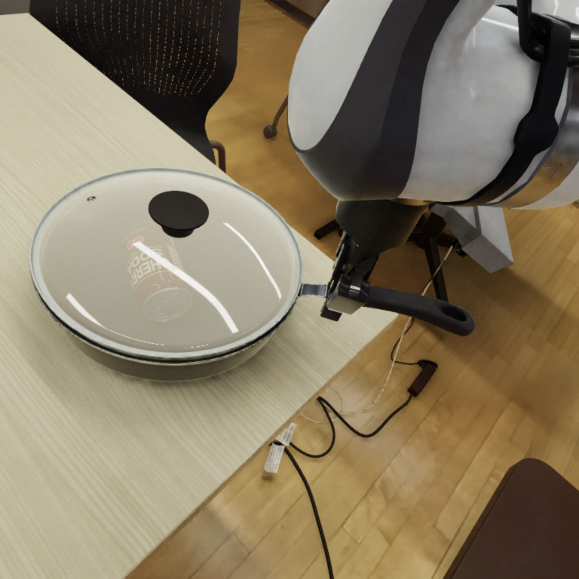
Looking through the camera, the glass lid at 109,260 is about 42.3 centimetres away.
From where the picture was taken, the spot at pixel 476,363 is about 155.3 centimetres away.
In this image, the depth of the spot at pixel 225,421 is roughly 44.5 centimetres.
